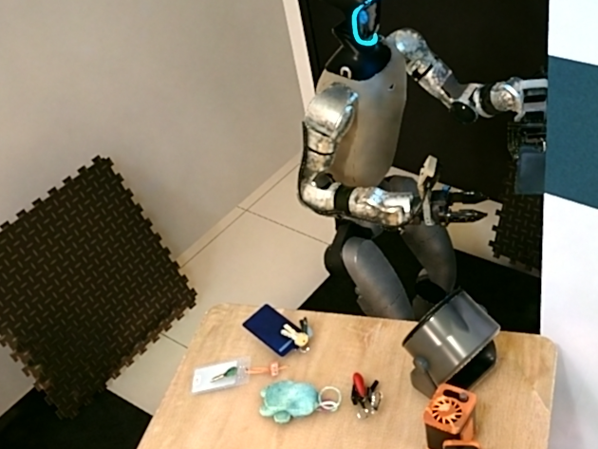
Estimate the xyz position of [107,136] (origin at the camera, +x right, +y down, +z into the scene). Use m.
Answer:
(-0.579, -0.268, 2.629)

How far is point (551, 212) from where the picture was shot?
1.322m

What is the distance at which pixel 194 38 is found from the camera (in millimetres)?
2776

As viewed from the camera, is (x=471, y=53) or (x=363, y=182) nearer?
(x=363, y=182)

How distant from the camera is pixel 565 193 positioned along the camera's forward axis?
1280mm

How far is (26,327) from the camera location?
2468mm

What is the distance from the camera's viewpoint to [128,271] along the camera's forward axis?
8.776ft

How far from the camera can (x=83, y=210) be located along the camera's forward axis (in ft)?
8.457

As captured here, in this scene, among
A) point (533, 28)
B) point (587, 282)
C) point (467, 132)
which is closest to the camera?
point (587, 282)

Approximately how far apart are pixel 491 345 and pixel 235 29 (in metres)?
1.770

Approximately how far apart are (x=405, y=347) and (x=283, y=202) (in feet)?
5.900

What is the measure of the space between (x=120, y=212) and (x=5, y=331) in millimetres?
490

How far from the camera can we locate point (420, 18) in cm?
269.2

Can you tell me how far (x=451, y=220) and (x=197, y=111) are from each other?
149.8 cm

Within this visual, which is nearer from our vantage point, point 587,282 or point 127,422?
point 587,282

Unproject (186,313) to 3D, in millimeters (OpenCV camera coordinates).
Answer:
(-371, 296, 2823)

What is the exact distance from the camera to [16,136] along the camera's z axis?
93.93 inches

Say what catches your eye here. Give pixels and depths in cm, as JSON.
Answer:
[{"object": "teal plush keychain", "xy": [299, 404], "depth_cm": 147.3}, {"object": "dark grey cylinder", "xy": [452, 355], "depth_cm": 135.5}, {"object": "dark blue card holder", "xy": [269, 321], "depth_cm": 162.8}]
